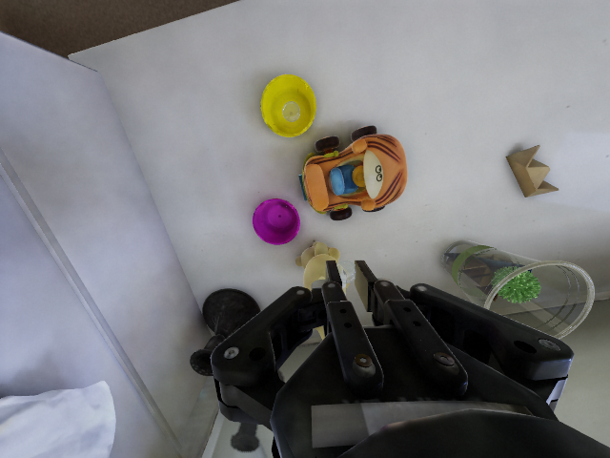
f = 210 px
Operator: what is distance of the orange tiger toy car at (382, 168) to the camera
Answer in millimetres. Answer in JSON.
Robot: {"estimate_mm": 217}
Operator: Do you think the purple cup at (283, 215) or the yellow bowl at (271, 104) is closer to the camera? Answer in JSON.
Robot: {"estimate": "yellow bowl"}
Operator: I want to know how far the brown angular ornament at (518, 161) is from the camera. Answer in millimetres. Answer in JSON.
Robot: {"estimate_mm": 255}
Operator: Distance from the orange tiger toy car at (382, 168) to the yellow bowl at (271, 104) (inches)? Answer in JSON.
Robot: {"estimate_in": 5.8}
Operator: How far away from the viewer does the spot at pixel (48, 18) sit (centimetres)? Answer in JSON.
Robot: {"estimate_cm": 94.7}
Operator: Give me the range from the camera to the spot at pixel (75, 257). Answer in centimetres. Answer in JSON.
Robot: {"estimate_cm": 19.2}
